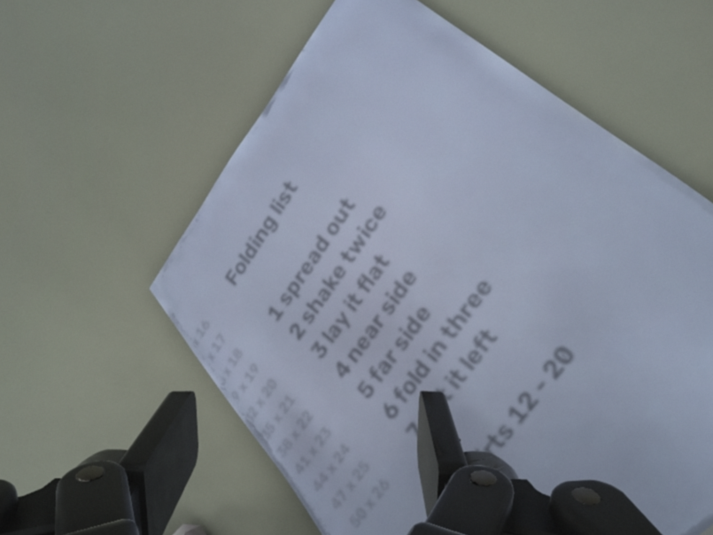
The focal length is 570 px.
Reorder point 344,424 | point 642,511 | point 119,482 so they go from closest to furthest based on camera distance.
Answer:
1. point 119,482
2. point 642,511
3. point 344,424

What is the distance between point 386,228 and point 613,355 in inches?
3.43

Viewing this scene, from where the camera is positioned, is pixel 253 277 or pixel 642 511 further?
pixel 253 277

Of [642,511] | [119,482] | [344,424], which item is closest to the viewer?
[119,482]

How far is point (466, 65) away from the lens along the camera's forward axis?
19.9 centimetres

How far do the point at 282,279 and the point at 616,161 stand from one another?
12.6 cm

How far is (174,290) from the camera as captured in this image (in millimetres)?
239

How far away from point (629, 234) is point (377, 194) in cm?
8.6

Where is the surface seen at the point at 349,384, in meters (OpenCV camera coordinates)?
(-0.003, 0.044, 0.214)

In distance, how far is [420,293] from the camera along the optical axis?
20.5 centimetres

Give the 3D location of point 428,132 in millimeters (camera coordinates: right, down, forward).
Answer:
(25, -48, 203)

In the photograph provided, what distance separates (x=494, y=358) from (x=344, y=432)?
2.47 inches

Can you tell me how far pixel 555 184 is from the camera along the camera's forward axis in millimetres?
191

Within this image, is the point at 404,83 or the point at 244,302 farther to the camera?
the point at 244,302

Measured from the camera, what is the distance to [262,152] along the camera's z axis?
224mm

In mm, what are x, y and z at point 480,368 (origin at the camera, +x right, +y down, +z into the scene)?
(43, 35, 199)

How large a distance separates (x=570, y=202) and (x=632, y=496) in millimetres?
96

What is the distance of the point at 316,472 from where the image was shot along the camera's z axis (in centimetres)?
21.8

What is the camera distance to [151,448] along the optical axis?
0.415 ft

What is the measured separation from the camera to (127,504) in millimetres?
105

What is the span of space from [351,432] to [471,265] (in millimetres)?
76

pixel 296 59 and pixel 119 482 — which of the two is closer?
pixel 119 482

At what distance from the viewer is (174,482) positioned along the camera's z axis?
0.459 feet
